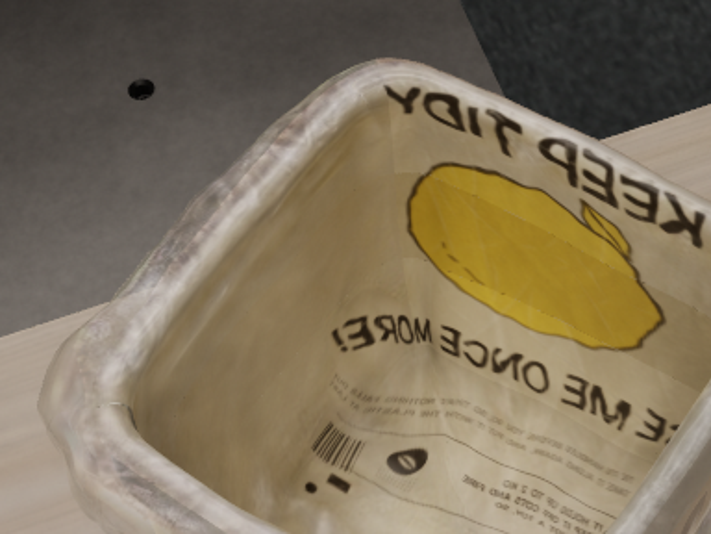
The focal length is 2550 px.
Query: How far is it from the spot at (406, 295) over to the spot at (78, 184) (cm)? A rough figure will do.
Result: 37
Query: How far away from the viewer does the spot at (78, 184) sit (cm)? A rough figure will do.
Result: 118
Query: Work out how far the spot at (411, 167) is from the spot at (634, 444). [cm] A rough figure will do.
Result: 12
